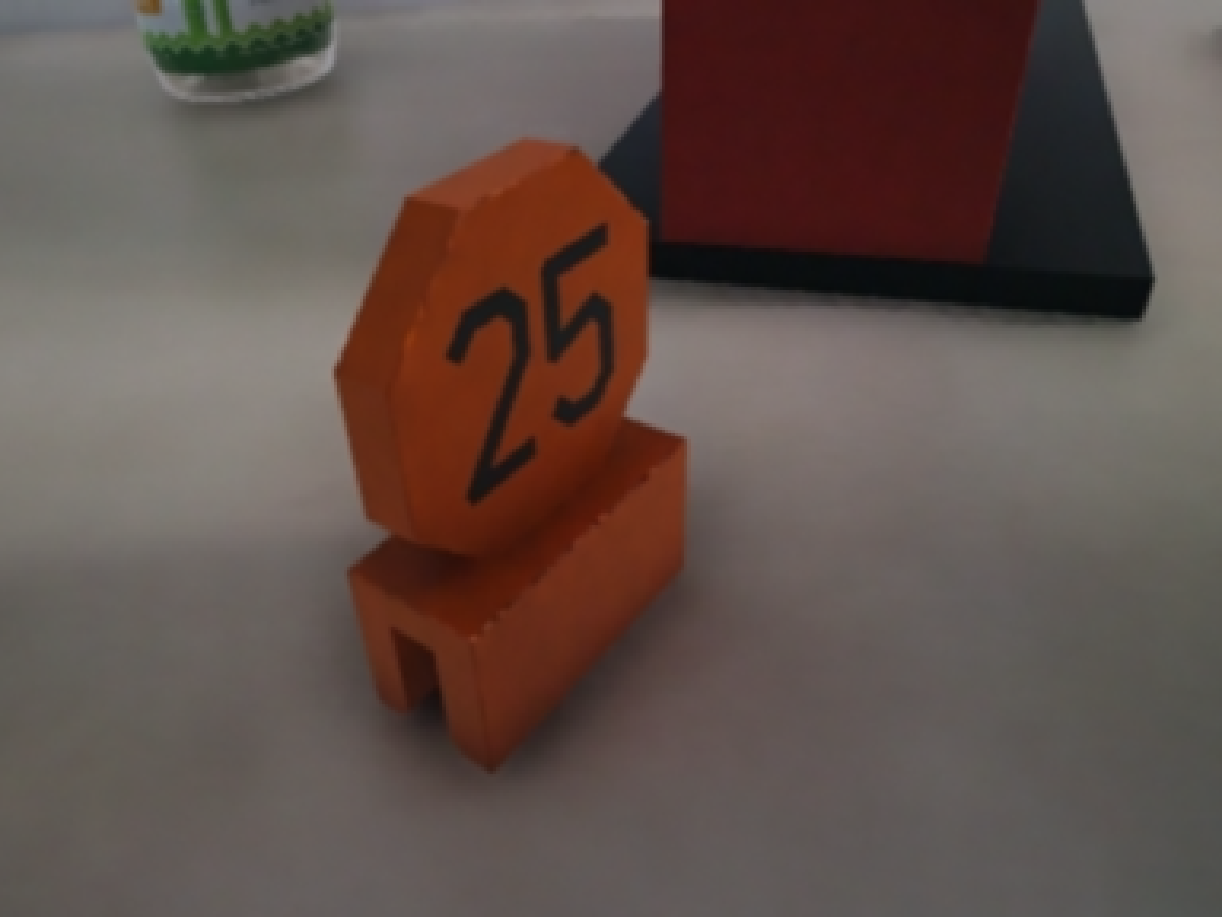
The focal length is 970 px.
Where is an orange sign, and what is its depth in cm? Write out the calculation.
Location: (523, 409)
Edges: (494, 153), (531, 731)
Size in pixels = sqrt((531 - 494)^2 + (731 - 153)^2) = 579 px
Physical size ≈ 6.1 cm
Depth = focal length * physical size / size in pixels = 970 * 6.1 / 579 = 10.2 cm
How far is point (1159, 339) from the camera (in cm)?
16.2
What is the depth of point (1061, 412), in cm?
14.8
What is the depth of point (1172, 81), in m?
0.262
